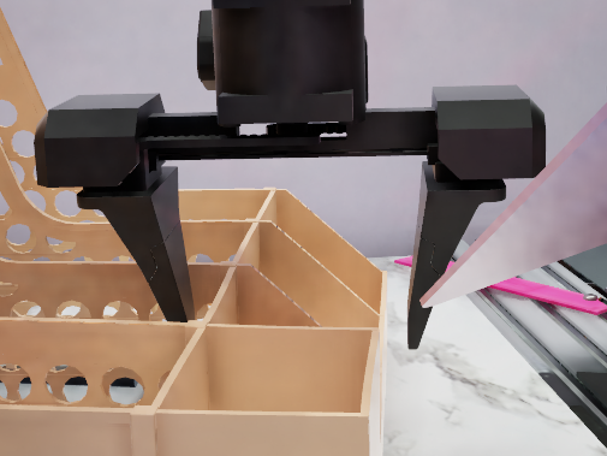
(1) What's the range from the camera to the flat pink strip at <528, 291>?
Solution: Around 30.4 in
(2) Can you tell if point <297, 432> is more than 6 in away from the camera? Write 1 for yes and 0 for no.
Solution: 1
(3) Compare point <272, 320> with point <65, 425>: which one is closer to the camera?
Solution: Point <65, 425>
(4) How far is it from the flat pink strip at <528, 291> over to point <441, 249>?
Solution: Around 13.6 in
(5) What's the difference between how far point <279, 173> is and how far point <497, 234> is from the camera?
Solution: Around 23.0 in
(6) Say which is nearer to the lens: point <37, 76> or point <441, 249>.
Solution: Point <441, 249>
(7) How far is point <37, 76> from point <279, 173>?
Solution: Around 7.4 in
